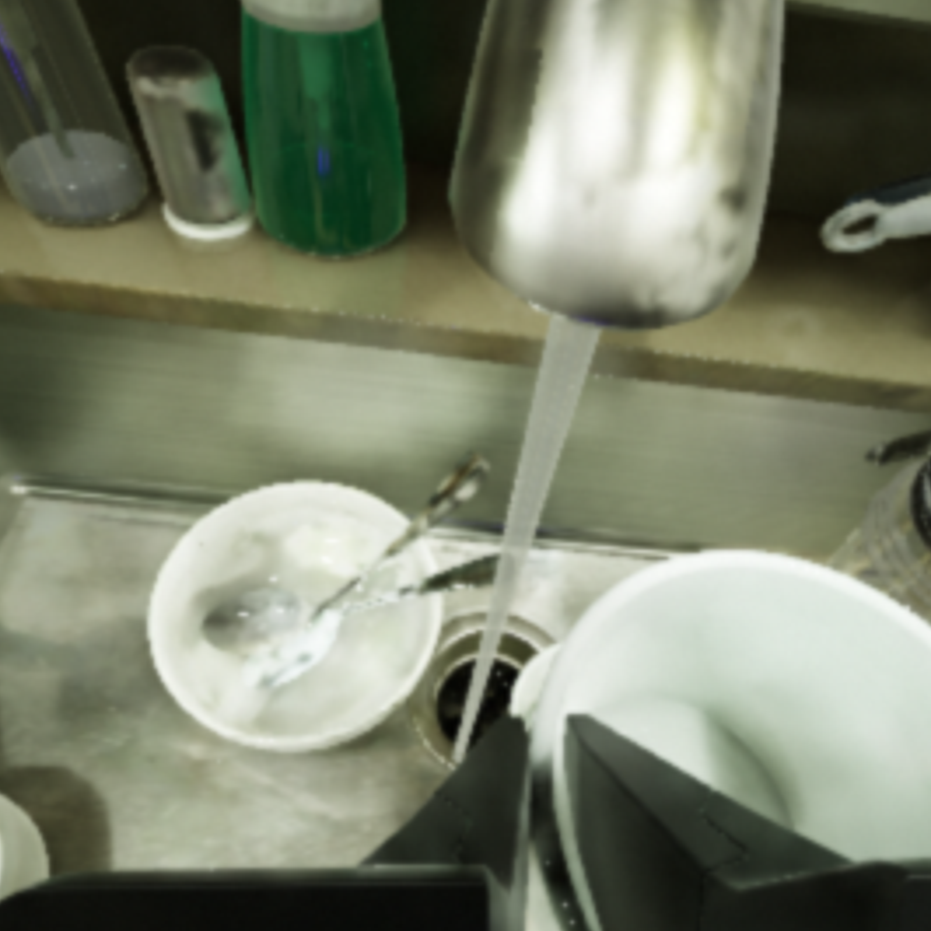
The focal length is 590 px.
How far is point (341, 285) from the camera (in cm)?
30.7
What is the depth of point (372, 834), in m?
0.346
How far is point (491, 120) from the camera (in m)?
0.084
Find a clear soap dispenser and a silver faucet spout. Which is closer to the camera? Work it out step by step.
Clear soap dispenser: pixel (19, 103), depth ≈ 26.3 cm
Silver faucet spout: pixel (600, 64), depth ≈ 7.6 cm
Comparison: 7.6 < 26.3
Answer: silver faucet spout
